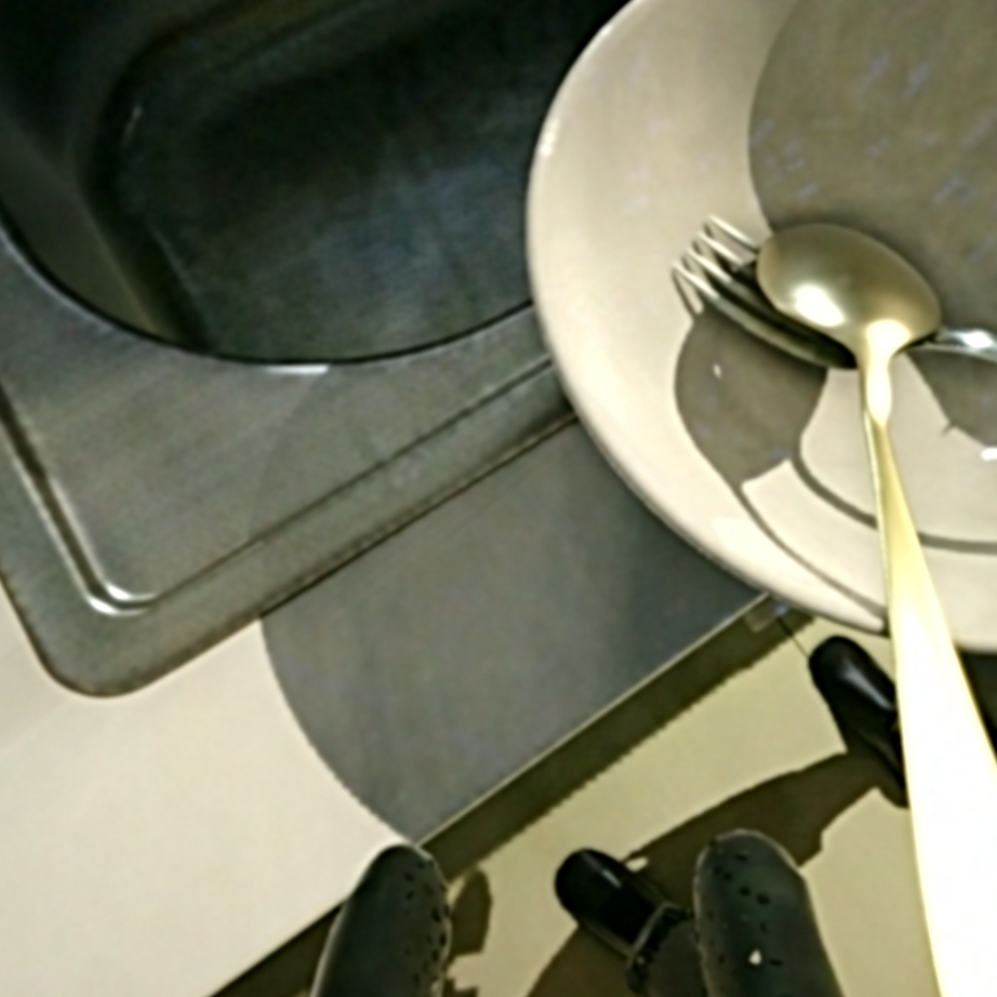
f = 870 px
Could you tell me how far to the left or right point (791, 31) is from the fingers, in inches? Reply in plain English.
I need to move sideways to line up with point (791, 31), and the move is 2.2 inches right.
Does the extended centerline of the gripper come within 1 inch of point (820, 357)?
No.
Estimate how much forward motion is left before the fingertips draw level with point (791, 31). Use inches. Reply in plain English.
The forward distance from the fingertips along the tool axis to point (791, 31) is 6.9 inches.
